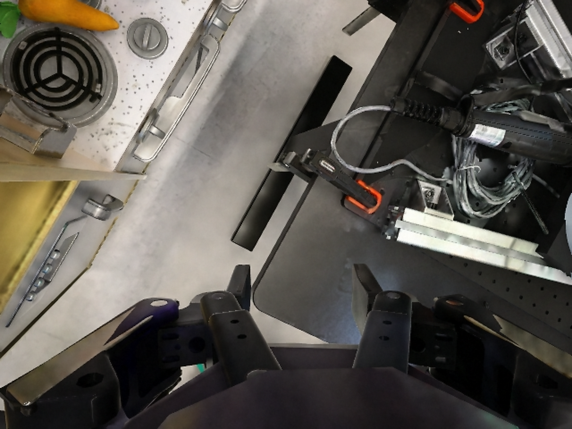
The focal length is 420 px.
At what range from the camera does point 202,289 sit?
1186 millimetres

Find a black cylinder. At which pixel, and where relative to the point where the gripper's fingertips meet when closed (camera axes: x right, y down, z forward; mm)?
(544, 138), offset (297, -122, 306)

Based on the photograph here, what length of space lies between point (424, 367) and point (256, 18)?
3.242 feet

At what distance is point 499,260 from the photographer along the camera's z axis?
512mm

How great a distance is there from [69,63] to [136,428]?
0.58m

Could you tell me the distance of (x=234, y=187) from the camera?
3.887ft

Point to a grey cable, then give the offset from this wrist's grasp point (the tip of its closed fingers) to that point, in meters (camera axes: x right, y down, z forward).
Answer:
(503,187), offset (0.269, -0.067, 0.344)

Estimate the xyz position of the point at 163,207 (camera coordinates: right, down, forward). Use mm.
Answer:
(-331, -18, 1142)

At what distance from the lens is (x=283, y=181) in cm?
118.1

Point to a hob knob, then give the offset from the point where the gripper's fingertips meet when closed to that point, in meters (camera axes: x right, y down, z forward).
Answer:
(149, 37), offset (-0.185, -0.265, 0.364)

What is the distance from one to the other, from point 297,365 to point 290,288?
404 mm

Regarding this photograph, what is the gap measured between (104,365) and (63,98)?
0.53 m

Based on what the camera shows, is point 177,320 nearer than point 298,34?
Yes

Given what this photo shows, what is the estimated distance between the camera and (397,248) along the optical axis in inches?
21.09

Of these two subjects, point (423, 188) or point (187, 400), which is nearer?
point (187, 400)

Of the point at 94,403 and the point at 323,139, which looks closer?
the point at 94,403

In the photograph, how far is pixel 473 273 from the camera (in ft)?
1.81

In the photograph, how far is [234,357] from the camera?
3.82 inches

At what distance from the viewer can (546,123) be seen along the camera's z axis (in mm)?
500

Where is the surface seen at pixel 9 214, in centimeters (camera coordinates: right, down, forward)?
(-25.2, 0.0, 38.7)
